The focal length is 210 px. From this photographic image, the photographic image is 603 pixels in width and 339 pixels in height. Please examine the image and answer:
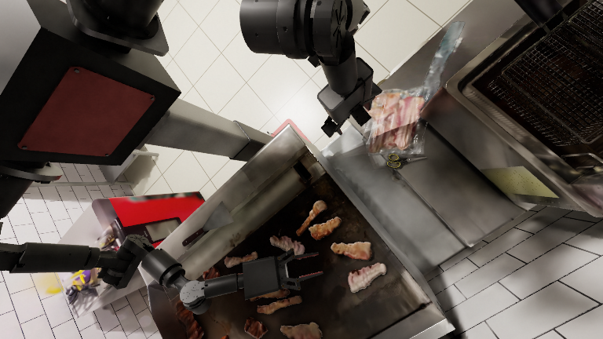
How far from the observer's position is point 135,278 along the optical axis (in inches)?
54.85

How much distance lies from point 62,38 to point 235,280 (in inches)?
24.87

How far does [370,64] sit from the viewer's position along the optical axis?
1.633 m

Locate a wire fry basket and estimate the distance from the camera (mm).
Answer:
(542,10), 362 mm

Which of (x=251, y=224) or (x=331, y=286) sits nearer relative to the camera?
(x=331, y=286)

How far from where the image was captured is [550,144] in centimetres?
53.9

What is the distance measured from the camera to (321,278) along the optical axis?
0.693 metres

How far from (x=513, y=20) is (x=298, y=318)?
130.1 centimetres

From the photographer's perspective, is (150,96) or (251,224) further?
(251,224)

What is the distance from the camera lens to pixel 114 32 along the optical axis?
39.3cm

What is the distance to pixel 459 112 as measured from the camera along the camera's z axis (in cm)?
57.3

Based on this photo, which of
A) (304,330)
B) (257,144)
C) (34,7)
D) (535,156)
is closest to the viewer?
(34,7)

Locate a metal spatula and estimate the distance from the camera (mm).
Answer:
[217, 221], 765 mm

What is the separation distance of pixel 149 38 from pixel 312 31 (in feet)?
1.429

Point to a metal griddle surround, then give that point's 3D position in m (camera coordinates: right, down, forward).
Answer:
(422, 324), at (0.325, 0.415, 0.553)

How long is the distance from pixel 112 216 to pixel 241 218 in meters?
1.058

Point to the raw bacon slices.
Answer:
[385, 130]

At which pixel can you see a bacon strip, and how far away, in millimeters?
(233, 260), 786 millimeters

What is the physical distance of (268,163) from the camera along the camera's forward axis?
717 millimetres

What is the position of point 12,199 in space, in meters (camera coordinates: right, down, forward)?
(-0.709, 0.074, 0.506)

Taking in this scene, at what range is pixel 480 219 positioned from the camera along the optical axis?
0.745 m

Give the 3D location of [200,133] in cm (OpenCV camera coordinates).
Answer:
(-37.9, -13.7, 77.6)
